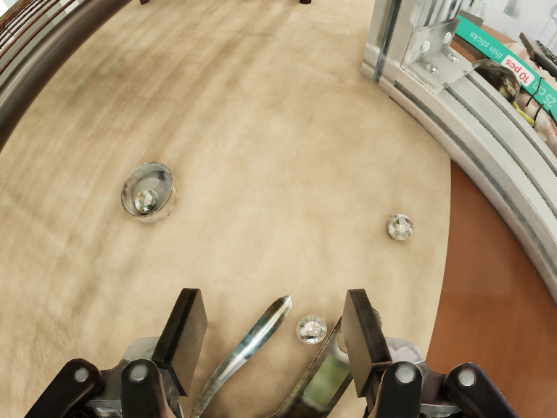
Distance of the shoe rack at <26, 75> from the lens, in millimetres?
That's 49 millimetres.

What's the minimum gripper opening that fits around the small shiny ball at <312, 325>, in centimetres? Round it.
Something like 2 centimetres.

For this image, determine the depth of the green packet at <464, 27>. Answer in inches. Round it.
The camera is 10 inches from the green packet at <464, 27>.

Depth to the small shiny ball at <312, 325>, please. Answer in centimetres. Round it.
15 centimetres from the camera.

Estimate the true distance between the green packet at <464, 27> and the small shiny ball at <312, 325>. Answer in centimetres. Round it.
Roughly 40 centimetres.

